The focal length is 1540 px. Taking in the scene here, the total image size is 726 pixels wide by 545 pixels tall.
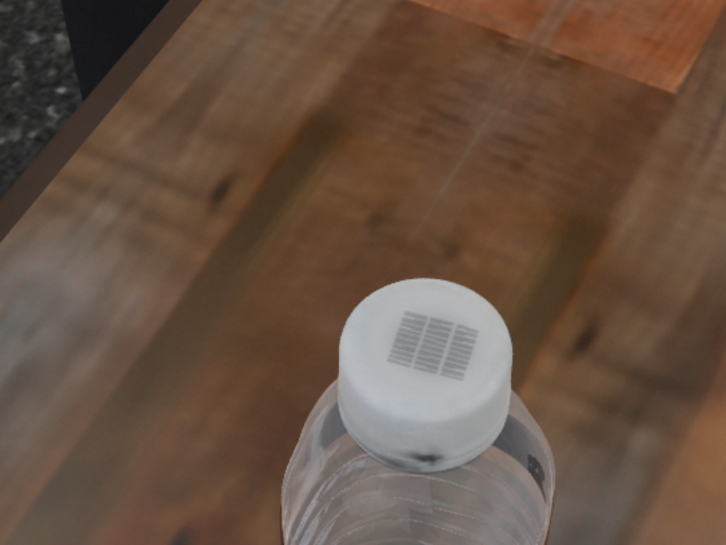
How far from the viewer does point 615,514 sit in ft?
1.448

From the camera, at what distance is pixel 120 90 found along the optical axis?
543 mm

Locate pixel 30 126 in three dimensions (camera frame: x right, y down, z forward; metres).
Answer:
(-0.316, -0.139, 1.461)

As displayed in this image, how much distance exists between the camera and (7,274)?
49.4 cm

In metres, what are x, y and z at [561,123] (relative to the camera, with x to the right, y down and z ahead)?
(0.069, -0.052, 0.533)

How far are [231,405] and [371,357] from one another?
186mm

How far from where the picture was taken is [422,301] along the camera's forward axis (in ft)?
0.959

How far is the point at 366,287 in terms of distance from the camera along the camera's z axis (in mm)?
490

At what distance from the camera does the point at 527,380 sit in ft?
1.539

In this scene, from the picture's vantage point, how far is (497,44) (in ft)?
1.825

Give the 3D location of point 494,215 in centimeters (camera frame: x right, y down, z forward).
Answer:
(4.3, -1.9, 50.8)

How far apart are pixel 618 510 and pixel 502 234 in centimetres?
10.5

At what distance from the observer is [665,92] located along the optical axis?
54.2 cm

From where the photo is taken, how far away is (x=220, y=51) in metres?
0.555
